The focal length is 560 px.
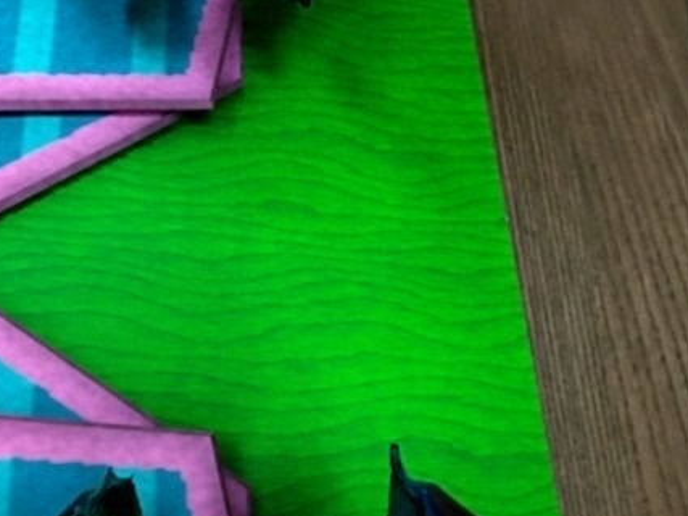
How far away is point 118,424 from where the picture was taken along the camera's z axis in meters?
0.101

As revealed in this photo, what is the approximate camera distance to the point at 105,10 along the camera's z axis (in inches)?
5.37

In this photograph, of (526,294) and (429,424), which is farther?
(526,294)

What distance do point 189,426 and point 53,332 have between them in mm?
35

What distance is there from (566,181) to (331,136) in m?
0.159

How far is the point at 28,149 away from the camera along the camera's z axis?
12.1 cm

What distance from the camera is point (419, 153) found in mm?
159

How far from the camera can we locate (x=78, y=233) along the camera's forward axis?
0.121 meters

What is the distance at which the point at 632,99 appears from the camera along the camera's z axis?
0.308 meters

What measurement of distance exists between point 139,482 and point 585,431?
18.7 centimetres

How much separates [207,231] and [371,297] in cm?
4.3

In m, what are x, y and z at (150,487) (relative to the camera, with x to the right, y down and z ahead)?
(-0.037, 0.044, 0.097)

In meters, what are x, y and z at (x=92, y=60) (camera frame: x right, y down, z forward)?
(-0.059, -0.046, 0.130)

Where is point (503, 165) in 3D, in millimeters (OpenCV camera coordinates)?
(69, -40, 267)

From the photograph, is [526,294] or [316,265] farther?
[526,294]

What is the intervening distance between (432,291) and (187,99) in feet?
0.248

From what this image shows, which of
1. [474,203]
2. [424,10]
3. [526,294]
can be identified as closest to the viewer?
[474,203]

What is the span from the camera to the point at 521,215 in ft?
0.849

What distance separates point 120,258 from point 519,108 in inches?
8.59

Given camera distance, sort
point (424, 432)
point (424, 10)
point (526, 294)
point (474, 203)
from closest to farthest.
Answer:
1. point (424, 432)
2. point (474, 203)
3. point (424, 10)
4. point (526, 294)

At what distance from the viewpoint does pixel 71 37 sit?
0.428ft

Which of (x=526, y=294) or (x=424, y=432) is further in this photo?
(x=526, y=294)

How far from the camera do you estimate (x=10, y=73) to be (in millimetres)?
122
